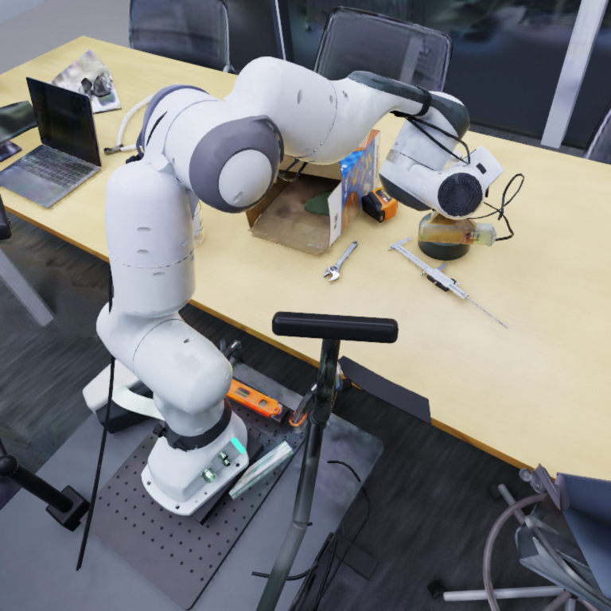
Input: i need the depth for the orange spirit level located at (268, 406)
Answer in cm. Answer in a sentence.
Output: I'd say 110.8 cm.
Input: how far away is the silver caliper located at (443, 282) from the camera in this shot
Answer in cm. Answer in a sentence.
Output: It's 115.6 cm away.
Input: Guess how far the chair located at (569, 543) is from the lens. Answer in cm. Answer in a sentence.
Output: The depth is 106.3 cm.
Input: Can you tell if the orange tape measure located at (383, 204) is closer to the camera than the laptop located at (41, 184)? Answer yes or no.
Output: yes
Input: Would you say the point at (450, 247) is behind the point at (81, 170), depth-wise, from the camera's view? Answer yes or no.
Output: no
Input: which is nearer, the point at (344, 160) or the point at (250, 522)
Answer in a sentence.
Output: That's the point at (250, 522).
